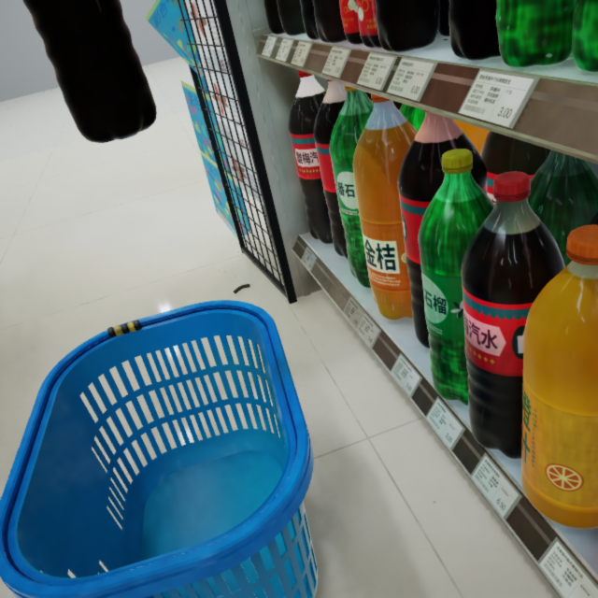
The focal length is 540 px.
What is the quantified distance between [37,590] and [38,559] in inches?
3.80

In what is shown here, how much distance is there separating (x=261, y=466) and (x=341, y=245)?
1.385 ft

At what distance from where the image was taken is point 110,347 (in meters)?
0.772

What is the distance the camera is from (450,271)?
555mm

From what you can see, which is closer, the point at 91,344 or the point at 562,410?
the point at 562,410

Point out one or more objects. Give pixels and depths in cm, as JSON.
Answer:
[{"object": "blue plastic basket", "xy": [240, 482], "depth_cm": 82.1}]

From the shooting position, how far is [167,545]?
0.752m

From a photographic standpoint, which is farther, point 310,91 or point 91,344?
point 310,91

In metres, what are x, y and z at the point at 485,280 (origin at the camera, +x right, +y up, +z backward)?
(0.163, 0.016, -0.474)

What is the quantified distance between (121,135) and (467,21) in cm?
26.4

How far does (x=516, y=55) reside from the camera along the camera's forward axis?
356 millimetres

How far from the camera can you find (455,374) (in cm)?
62.7

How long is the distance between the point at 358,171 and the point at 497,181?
300 millimetres

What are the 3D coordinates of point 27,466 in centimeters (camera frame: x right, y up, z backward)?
(-29.2, -18.0, -58.1)

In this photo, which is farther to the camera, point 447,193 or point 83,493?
point 83,493

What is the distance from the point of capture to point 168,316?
78.8 cm

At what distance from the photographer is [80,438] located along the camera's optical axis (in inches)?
28.07

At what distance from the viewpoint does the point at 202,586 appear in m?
0.491
